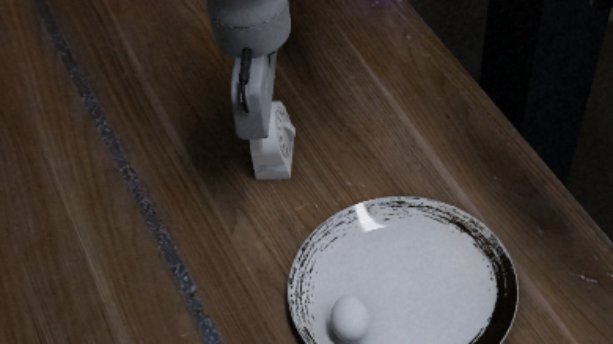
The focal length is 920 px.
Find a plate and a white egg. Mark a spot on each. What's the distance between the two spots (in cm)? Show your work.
Plate: pixel (447, 275), depth ≈ 107.2 cm
White egg: pixel (354, 327), depth ≈ 101.0 cm
Gap in the image plane ≈ 13.0 cm
Depth gap = 107.2 - 101.0 = 6.2 cm
Total distance = √(gap in the image plane² + depth gap²) = √(13.0² + 6.2²) = 14.4 cm
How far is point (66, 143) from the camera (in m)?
1.281
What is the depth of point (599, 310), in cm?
102.3
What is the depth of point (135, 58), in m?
1.354
